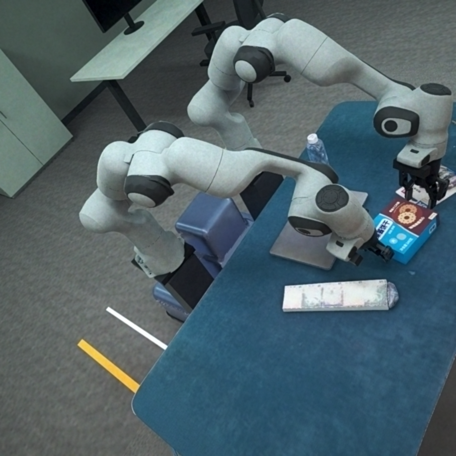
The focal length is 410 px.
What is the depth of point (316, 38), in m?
1.002
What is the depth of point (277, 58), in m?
1.064
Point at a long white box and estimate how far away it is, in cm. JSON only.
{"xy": [339, 299], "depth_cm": 109.8}
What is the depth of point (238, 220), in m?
1.631
